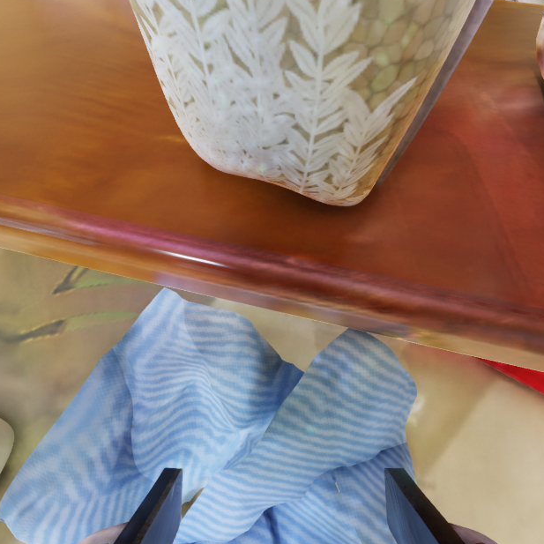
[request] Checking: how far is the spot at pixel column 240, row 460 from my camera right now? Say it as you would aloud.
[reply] Nineteen centimetres
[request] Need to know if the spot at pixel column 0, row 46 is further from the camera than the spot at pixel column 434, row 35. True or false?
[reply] True
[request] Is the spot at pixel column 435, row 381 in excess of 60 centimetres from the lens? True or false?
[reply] False
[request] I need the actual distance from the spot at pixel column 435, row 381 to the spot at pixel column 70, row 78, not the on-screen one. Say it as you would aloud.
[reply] Thirty-five centimetres
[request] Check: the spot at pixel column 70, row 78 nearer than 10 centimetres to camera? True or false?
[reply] False
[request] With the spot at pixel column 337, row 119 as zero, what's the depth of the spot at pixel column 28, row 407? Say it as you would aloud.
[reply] Sixteen centimetres
